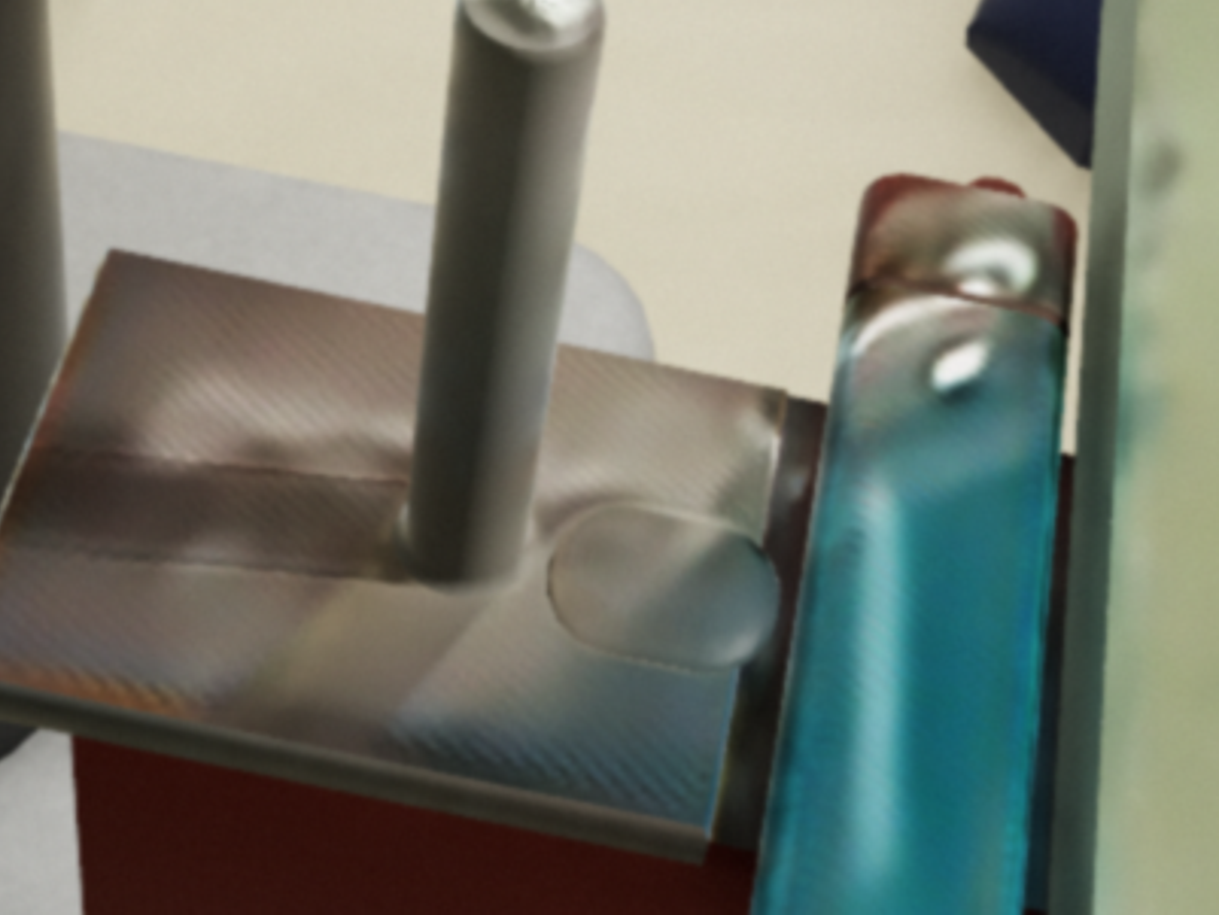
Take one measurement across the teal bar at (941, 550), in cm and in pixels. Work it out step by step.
Actual span ≈ 2.2 cm
Edge pixels: (808, 540), (1051, 560)
Apparent span = √((1051 - 808)² + (560 - 540)²) = 244 px
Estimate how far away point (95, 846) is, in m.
0.252
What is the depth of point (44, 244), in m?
0.751
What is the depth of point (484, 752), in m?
0.234
